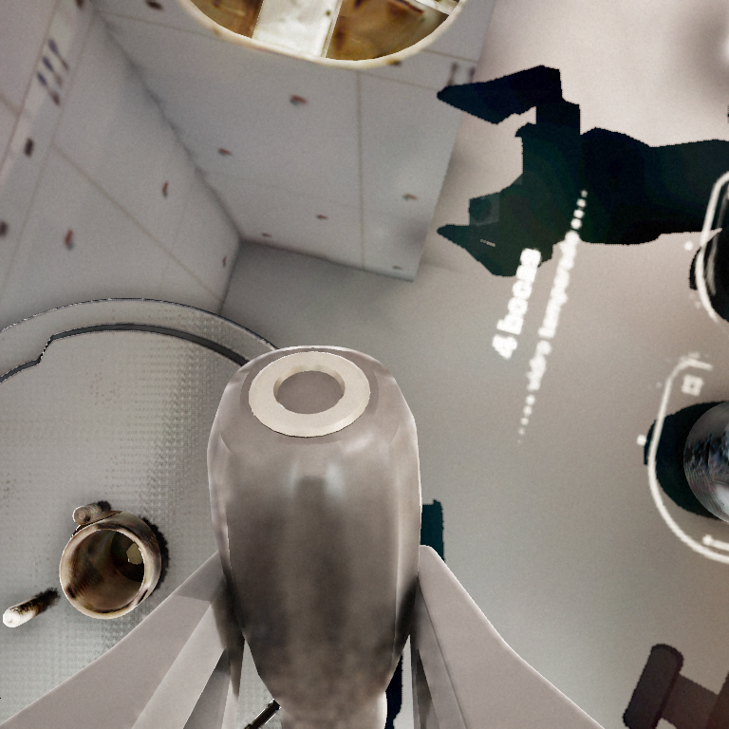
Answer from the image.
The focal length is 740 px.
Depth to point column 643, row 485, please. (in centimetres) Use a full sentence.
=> From where the picture was taken, point column 643, row 485 is about 23.8 centimetres away.
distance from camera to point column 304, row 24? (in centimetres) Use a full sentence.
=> The estimated depth of point column 304, row 24 from the camera is 27.3 centimetres.
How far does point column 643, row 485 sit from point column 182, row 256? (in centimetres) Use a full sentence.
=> The distance separating point column 182, row 256 and point column 643, row 485 is roughly 16.8 centimetres.
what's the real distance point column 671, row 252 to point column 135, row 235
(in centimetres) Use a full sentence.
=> The 3D distance between point column 671, row 252 and point column 135, row 235 comes to 17.9 centimetres.
